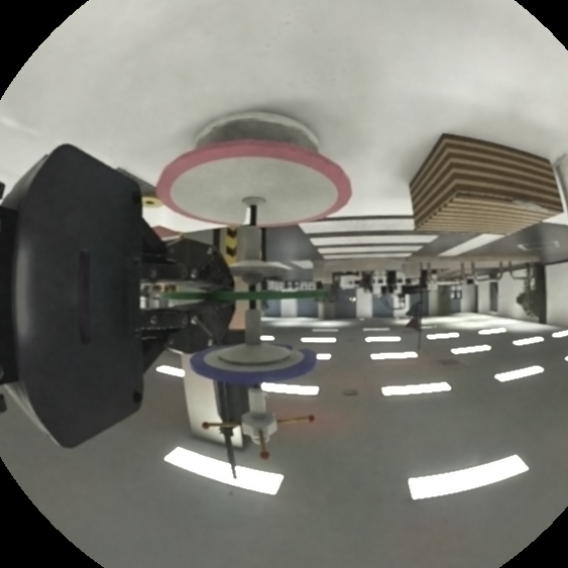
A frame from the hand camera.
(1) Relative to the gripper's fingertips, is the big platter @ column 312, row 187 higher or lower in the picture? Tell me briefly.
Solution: The big platter @ column 312, row 187 is higher in the picture.
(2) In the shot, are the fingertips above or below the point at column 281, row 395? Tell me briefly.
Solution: In the shot, the fingertips are above the point at column 281, row 395.
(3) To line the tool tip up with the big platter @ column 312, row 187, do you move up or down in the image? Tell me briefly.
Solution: Up, in the camera frame.
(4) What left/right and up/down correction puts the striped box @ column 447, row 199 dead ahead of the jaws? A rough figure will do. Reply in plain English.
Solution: 9 inches right and 4 inches up to line up with the striped box.
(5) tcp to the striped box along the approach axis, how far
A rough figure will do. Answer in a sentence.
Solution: The striped box is 2 inches ahead.
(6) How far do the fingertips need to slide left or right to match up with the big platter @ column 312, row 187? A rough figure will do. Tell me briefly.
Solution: 3 inches right.
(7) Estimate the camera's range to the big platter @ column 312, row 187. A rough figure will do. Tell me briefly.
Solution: Looks like 9 inches.
